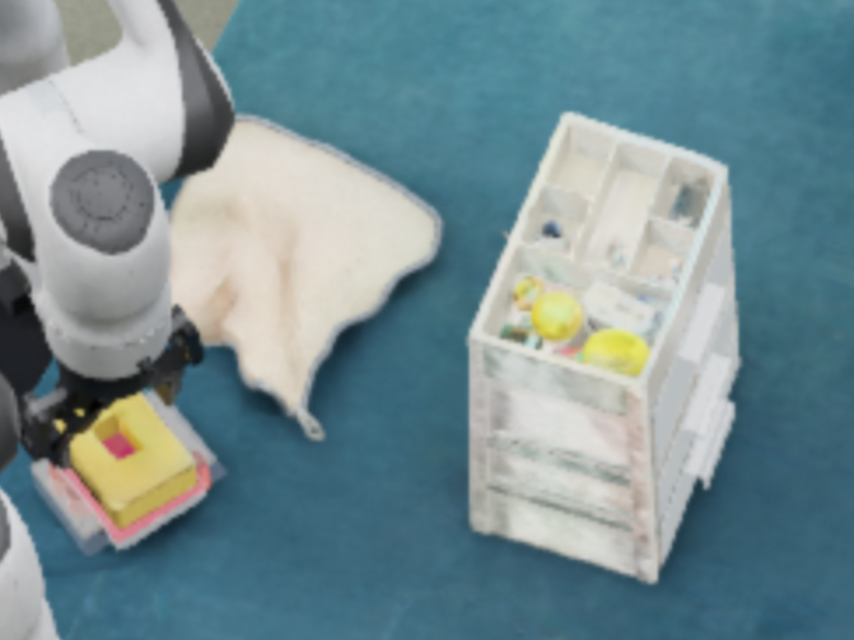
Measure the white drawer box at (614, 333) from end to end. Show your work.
True span ~ 31.4 cm
Edge pixels: (546, 548), (674, 147)
Span in the image = sqrt((674 - 546)**2 + (548 - 147)**2) = 421 px
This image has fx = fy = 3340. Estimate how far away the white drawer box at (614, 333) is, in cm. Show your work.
Distance = focal length * true span / span in the image = 3340 * 31.4 / 421 = 249.1 cm
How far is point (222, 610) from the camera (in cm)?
244.5
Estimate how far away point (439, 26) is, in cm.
276.4
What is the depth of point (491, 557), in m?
2.449
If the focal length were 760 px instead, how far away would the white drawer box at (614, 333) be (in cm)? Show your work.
Distance = focal length * true span / span in the image = 760 * 31.4 / 421 = 56.7 cm
